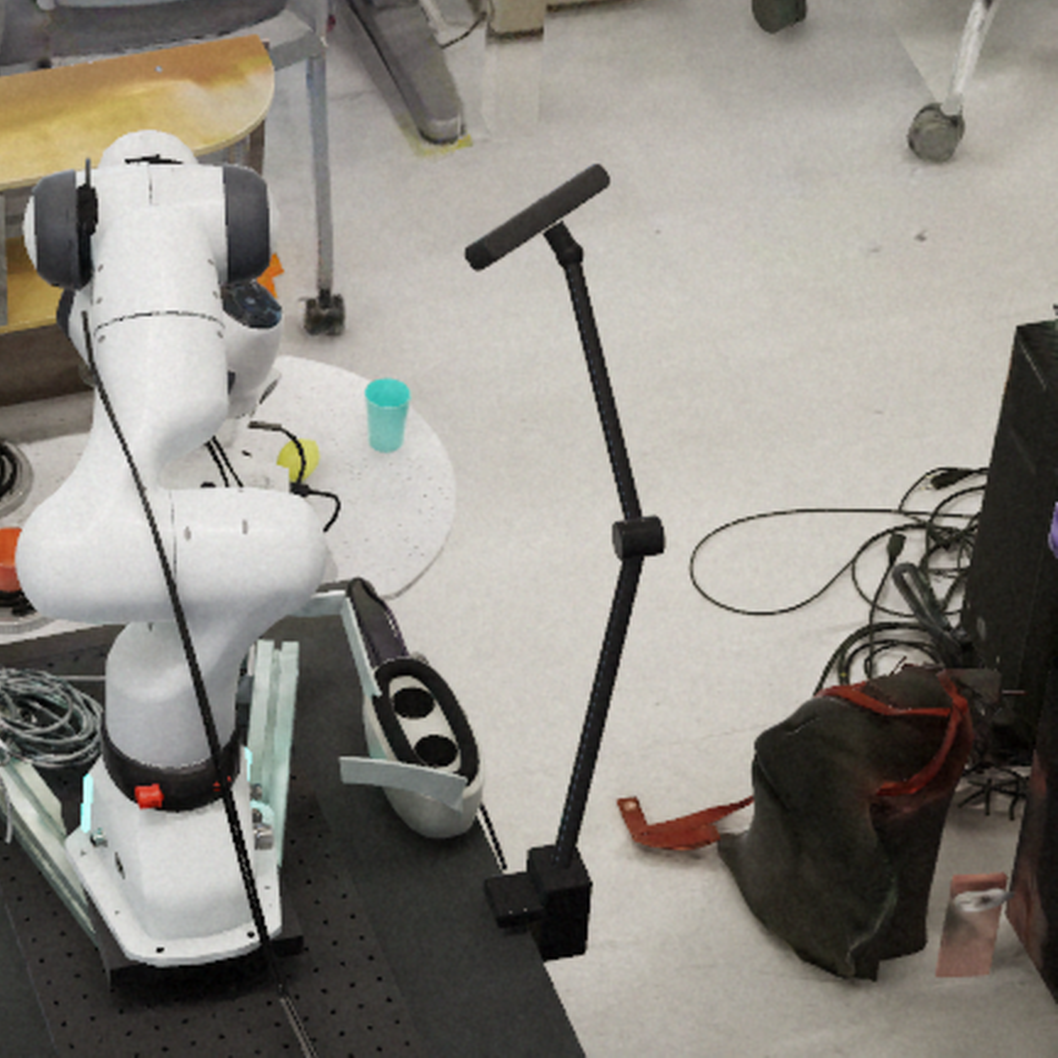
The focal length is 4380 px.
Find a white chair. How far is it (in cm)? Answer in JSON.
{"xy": [936, 128], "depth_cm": 582.7}
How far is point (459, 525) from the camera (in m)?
5.314
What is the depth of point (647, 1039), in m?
4.702
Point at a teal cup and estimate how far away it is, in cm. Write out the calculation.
Position in the image: (385, 439)
Endpoints: (388, 377), (388, 453)
Size in pixels = 453 - 377 = 76 px
Physical size ≈ 7.9 cm
Distance from the camera = focal length × physical size / size in pixels = 4380 × 7.9 / 76 = 455.3 cm
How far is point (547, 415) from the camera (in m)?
5.470
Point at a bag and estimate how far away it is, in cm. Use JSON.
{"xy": [809, 831], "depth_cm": 463.2}
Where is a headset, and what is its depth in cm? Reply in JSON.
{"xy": [407, 750], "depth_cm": 392.1}
